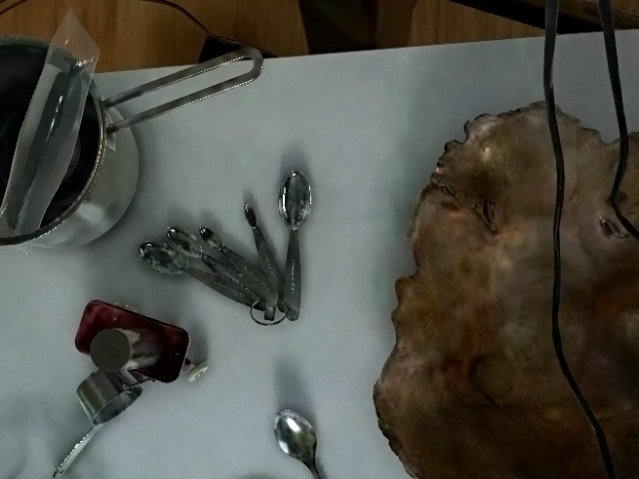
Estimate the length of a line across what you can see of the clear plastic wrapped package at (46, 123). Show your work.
Real size ≈ 4.2 cm
Edge pixels: (25, 117), (77, 133)
Size in pixels = √((77 - 25)² + (133 - 117)²) = 54 px
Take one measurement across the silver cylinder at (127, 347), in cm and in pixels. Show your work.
Real size ≈ 3.1 cm
Edge pixels: (127, 329), (127, 369)
Size in pixels = 369 - 329 = 40 px
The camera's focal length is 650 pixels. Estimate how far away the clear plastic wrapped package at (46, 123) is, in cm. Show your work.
Depth = focal length · real size / size in pixels = 650 · 4.2 / 54 = 50.6 cm
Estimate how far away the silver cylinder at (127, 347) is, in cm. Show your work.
Depth = focal length · real size / size in pixels = 650 · 3.1 / 40 = 50.4 cm
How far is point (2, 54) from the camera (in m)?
0.537
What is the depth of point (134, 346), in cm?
49.3
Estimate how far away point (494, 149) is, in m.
0.515
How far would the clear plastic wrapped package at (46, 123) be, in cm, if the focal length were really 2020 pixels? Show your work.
Depth = focal length · real size / size in pixels = 2020 · 4.2 / 54 = 157.1 cm
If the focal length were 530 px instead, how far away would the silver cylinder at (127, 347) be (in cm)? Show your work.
Depth = focal length · real size / size in pixels = 530 · 3.1 / 40 = 41.1 cm
